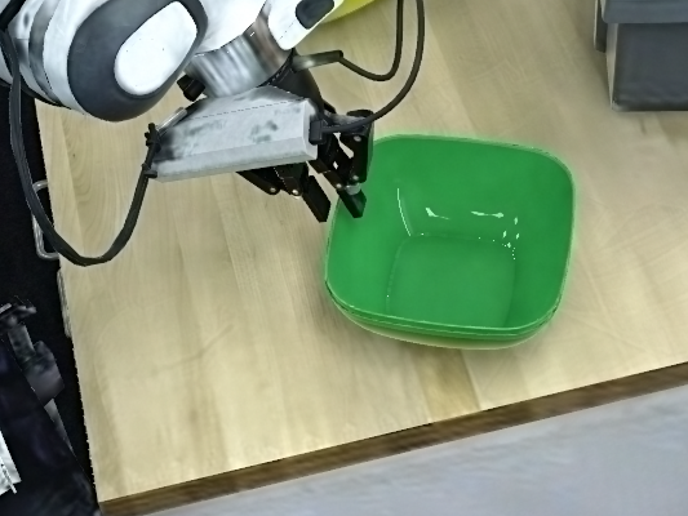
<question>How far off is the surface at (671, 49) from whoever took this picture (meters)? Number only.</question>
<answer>1.32</answer>
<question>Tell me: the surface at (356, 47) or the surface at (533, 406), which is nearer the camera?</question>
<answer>surface at (533, 406)</answer>
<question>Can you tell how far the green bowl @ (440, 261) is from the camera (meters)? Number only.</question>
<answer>1.28</answer>
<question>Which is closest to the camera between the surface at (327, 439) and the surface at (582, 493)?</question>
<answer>surface at (327, 439)</answer>
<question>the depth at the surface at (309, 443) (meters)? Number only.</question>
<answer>1.19</answer>
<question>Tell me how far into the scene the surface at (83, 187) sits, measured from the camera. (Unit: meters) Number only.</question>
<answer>1.37</answer>
